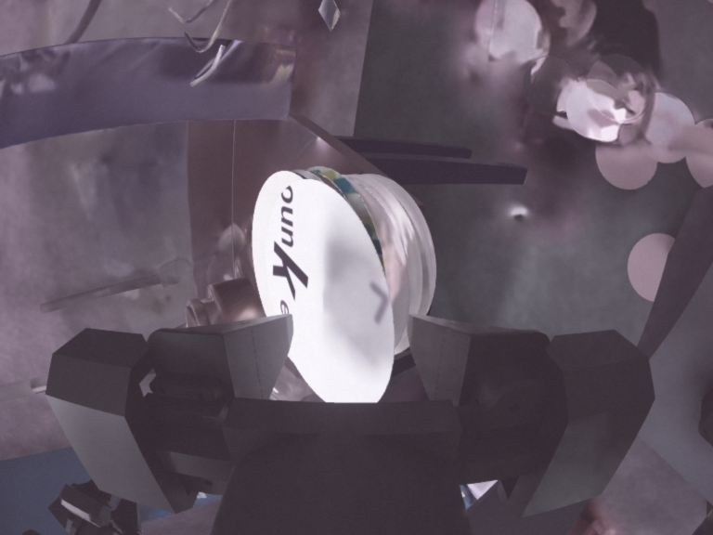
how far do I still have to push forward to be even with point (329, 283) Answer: 1.3 cm
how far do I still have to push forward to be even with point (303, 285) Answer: 3.6 cm
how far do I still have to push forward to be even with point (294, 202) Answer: 4.1 cm
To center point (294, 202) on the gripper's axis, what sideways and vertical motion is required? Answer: left: 3.2 cm; up: 5.4 cm
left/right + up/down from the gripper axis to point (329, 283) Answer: left: 1.1 cm; up: 1.5 cm
